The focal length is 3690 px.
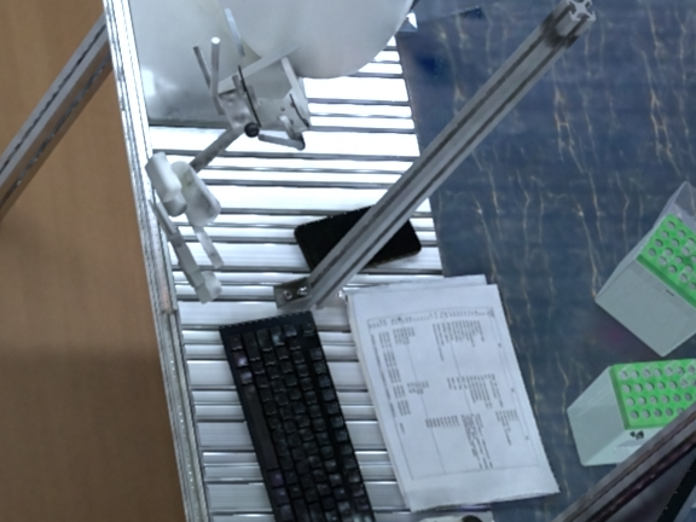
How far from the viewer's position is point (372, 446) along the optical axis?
14.825 ft

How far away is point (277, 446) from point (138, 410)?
2.819ft

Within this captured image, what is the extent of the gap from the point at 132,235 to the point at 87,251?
80mm

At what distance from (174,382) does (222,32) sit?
1.607 feet

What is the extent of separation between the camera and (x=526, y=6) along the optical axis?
490.0 cm

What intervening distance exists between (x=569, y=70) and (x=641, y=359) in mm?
416

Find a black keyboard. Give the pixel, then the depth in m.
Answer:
[330,481], 4.433 m

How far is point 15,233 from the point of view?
5.308 meters

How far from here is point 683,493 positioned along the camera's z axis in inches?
159.02

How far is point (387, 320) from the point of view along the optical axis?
4.585 m

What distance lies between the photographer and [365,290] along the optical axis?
15.063ft

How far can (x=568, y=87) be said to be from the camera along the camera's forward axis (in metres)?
4.870

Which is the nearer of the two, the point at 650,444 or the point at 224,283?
the point at 650,444

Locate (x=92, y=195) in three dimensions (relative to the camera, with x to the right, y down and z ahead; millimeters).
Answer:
(-373, -96, 5388)

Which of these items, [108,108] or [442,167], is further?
[108,108]

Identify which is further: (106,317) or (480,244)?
(106,317)

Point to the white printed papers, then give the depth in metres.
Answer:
[421,389], 4.567 metres

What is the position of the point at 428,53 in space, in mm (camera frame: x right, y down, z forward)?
(104, -269, 4801)

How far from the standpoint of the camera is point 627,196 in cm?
483.2
